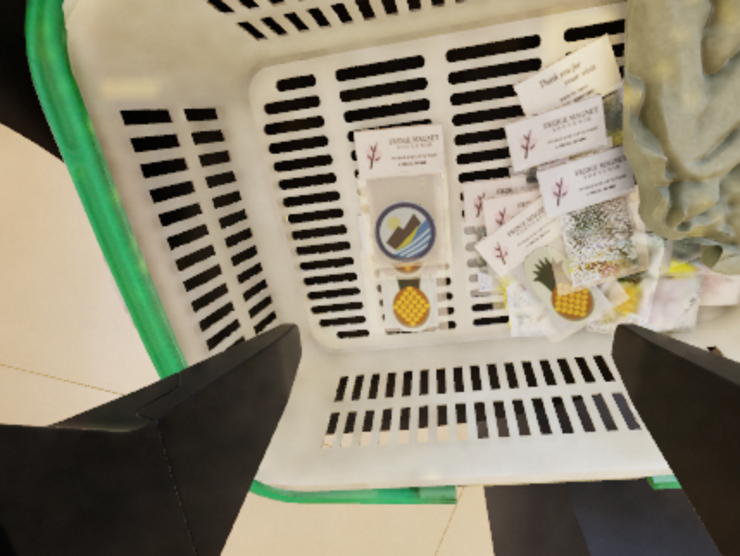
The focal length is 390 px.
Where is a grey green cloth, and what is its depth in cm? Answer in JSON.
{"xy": [720, 56], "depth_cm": 20.5}
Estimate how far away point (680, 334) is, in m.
0.30
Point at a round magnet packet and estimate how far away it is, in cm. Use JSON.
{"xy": [406, 228], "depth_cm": 28.4}
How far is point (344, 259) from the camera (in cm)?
31.5
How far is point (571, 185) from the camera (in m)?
0.26
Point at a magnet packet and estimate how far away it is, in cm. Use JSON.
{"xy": [639, 315], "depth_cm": 29.6}
